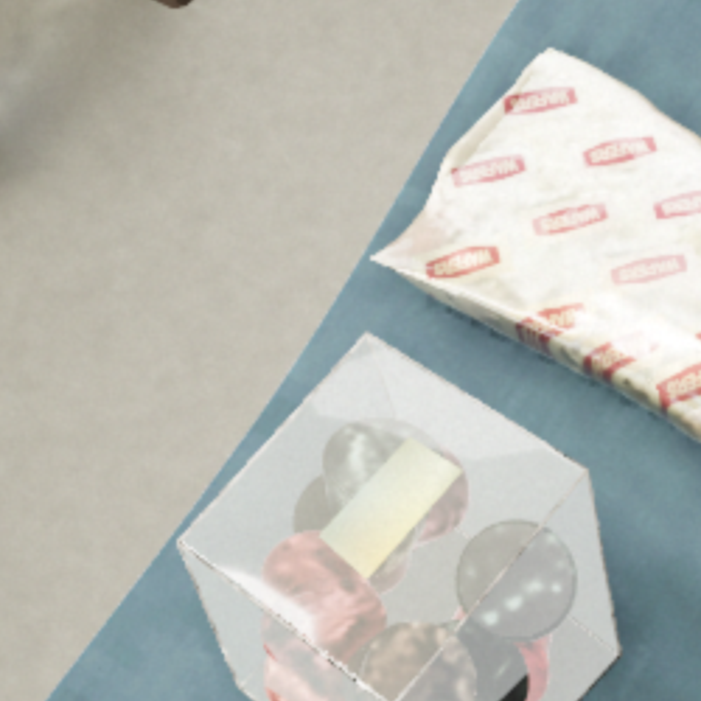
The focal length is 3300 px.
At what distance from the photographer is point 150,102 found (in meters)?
1.966

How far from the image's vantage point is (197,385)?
73.78 inches

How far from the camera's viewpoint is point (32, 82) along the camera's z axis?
198.1cm

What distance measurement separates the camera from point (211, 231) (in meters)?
1.921

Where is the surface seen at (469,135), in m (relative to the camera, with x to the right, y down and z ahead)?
(0.037, -0.067, 1.027)

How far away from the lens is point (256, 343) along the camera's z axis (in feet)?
6.178

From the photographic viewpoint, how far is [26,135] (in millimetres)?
1964

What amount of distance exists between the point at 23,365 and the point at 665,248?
937 mm

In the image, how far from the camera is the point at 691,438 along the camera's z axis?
1.002 meters

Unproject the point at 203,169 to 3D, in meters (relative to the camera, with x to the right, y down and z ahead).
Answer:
(-0.087, -0.106, 1.941)

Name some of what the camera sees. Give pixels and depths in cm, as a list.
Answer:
- clear box (329, 607): 86.6 cm

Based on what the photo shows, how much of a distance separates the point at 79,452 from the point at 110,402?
3.5cm

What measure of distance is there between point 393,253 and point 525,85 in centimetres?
7.2

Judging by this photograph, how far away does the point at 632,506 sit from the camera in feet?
3.260

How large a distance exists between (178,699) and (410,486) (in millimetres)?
139
